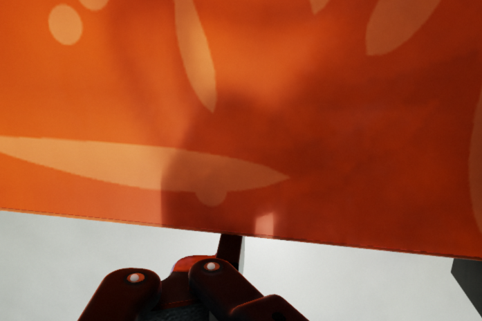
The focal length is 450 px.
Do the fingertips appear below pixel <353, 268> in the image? No.
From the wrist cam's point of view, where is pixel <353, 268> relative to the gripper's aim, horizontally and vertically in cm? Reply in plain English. You'd go 1.6 cm to the right and 5.6 cm down.
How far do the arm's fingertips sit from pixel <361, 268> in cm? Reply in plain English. I'd put it at 8.6 cm.
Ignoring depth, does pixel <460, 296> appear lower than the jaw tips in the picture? Yes.
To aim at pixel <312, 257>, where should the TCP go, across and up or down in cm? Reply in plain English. Shift it 0.7 cm to the left and 5.1 cm down.
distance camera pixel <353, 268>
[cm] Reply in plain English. Looks like 24.9 cm.
